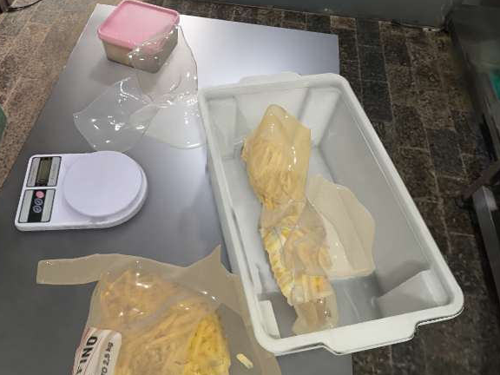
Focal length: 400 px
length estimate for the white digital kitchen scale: 9 inches.
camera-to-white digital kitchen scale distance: 28 inches.
